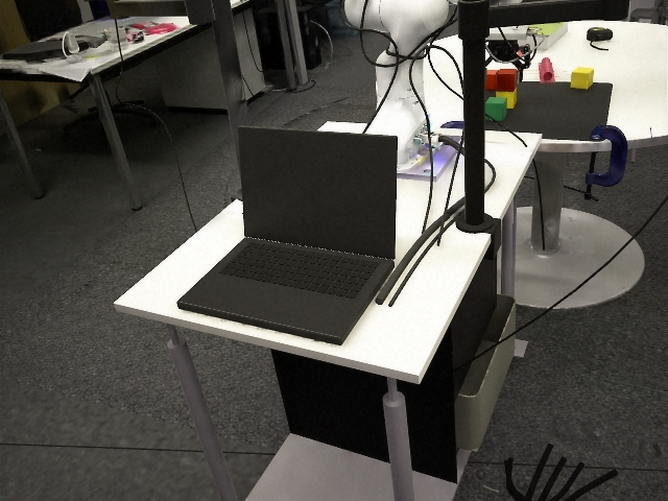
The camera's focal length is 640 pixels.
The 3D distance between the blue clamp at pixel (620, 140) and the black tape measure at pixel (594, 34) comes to 0.88 meters.
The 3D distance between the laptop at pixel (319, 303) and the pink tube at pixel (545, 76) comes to 1.31 meters.
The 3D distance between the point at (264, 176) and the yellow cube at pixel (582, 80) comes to 1.12 meters.
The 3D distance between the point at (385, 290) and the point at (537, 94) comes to 1.08 meters.
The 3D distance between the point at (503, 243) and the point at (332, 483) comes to 0.78 meters.
